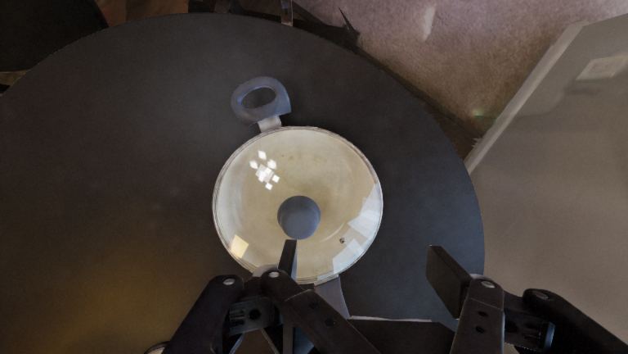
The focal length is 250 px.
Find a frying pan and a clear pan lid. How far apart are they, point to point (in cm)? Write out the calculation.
Frying pan: pixel (272, 112), depth ≈ 36.0 cm
Clear pan lid: pixel (327, 174), depth ≈ 37.4 cm
Gap across the image ≈ 11.8 cm
Depth gap = 37.4 − 36.0 = 1.4 cm
Total distance = √(gap across the image² + depth gap²) = √(11.8² + 1.4²) = 11.9 cm
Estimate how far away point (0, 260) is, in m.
0.47
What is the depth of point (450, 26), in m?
1.11
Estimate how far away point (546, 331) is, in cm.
9.9
